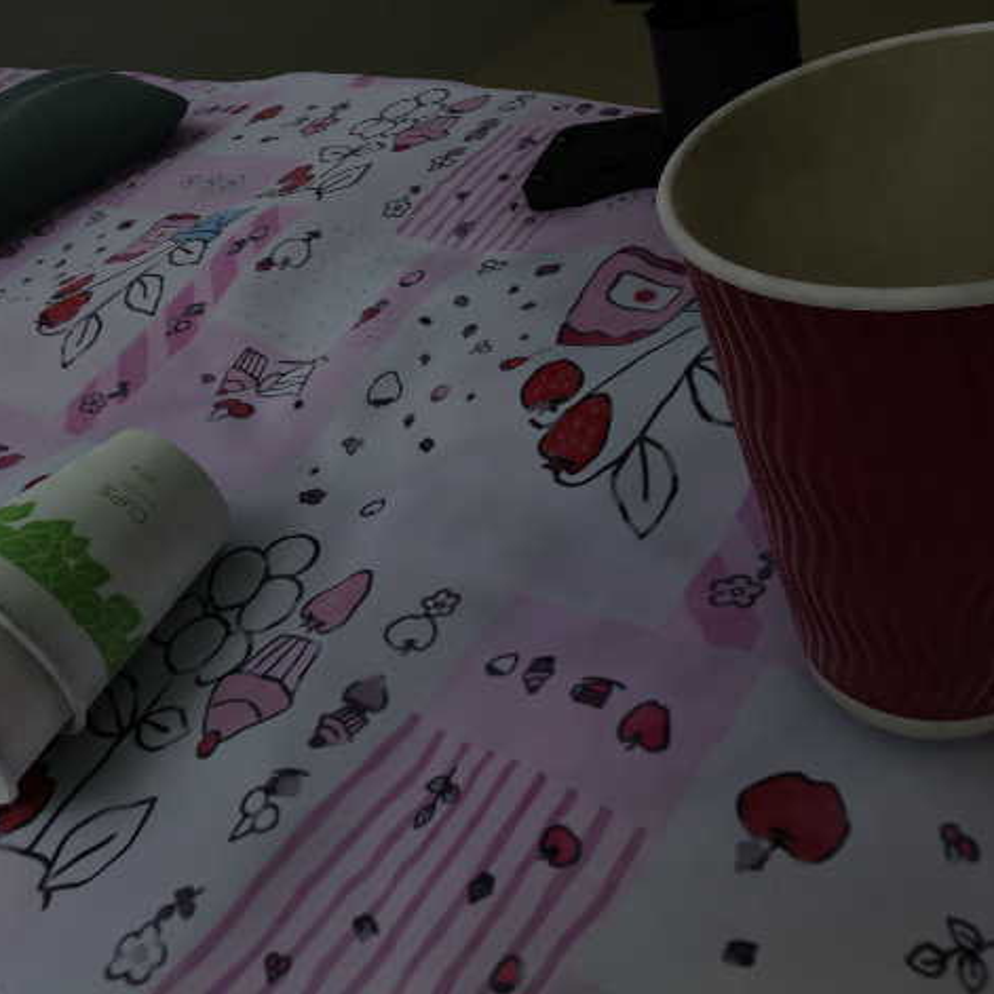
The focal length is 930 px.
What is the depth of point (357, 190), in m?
0.501
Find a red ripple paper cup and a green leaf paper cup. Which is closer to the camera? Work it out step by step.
Red ripple paper cup: at (902, 418), depth ≈ 13.9 cm
Green leaf paper cup: at (98, 585), depth ≈ 27.9 cm
Comparison: 13.9 < 27.9
Closer: red ripple paper cup
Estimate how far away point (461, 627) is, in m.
0.284
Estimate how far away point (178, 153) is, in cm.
64.5
